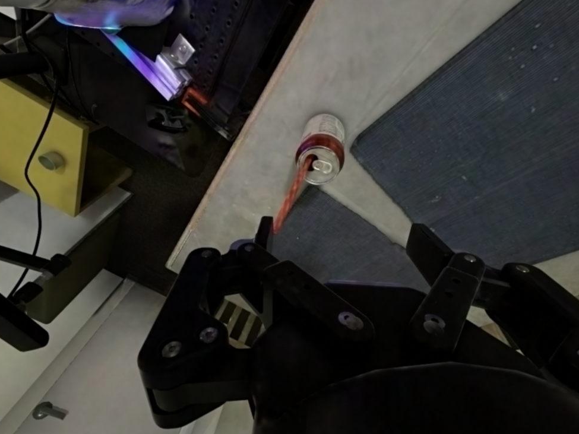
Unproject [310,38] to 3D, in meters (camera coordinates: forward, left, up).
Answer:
(0.340, -0.029, 0.243)

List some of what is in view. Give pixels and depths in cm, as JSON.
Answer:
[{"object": "thin orange-brown rod", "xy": [279, 221], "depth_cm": 26.9}]

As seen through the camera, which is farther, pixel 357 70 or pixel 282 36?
pixel 282 36

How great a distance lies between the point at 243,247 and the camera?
116mm

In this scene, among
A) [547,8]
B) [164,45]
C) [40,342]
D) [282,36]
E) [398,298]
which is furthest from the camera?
[282,36]

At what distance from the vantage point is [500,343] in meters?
0.07

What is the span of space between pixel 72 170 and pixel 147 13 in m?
0.96

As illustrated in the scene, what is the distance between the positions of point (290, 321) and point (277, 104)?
1.264 ft

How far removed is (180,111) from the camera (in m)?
0.46

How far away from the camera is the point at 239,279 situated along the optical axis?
0.375ft

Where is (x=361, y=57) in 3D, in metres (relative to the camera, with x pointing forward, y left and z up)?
(0.343, -0.099, 0.219)

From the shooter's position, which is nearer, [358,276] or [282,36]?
[358,276]

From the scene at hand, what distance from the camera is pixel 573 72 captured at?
31.2cm

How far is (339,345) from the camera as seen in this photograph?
0.233ft

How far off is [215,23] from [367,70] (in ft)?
0.74

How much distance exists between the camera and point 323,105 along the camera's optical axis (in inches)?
15.32

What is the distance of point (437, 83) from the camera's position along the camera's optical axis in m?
0.34

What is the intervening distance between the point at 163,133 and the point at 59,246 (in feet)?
4.11
